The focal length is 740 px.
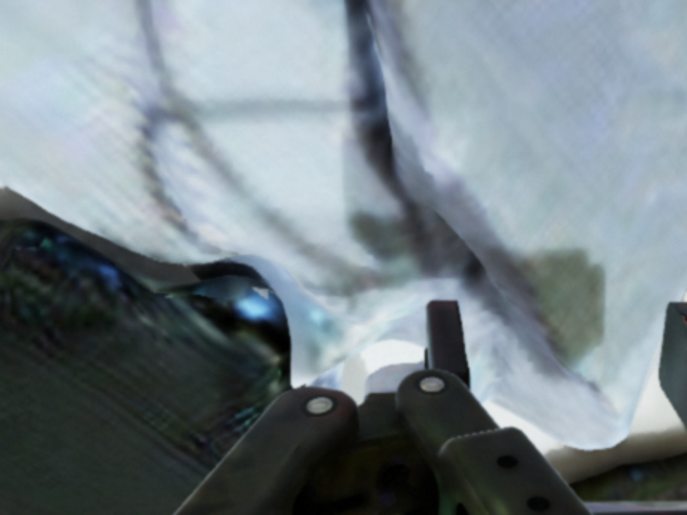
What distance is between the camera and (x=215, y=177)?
7.07 inches

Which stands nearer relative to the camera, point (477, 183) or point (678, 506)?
point (678, 506)

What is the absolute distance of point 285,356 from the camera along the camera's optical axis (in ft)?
0.79

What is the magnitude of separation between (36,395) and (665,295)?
18.9 cm

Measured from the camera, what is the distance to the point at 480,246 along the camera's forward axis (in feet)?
0.56

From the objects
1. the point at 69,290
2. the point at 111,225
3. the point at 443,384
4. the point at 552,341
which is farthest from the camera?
the point at 69,290

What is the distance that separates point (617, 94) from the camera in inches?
6.55

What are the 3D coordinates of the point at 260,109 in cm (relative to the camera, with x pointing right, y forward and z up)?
(-1.8, 17.1, 3.3)

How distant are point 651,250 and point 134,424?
0.17 meters

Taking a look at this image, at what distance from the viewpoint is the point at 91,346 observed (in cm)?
22.7

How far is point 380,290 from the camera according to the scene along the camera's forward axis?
207 mm

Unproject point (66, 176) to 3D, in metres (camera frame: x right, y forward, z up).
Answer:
(-0.069, 0.197, 0.020)

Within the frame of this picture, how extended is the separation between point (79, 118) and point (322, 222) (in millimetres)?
65

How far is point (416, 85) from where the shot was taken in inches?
5.96

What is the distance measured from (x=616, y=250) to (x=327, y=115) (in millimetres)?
79

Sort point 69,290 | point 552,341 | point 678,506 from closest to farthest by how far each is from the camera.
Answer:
point 678,506 < point 552,341 < point 69,290

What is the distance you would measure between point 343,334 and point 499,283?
0.226ft

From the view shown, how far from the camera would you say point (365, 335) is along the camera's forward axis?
0.780 ft

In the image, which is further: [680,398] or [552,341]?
[552,341]

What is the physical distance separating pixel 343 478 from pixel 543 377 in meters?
0.11

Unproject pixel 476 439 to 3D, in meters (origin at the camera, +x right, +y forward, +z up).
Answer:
(0.018, 0.097, -0.025)

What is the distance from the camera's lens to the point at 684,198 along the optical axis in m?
0.18
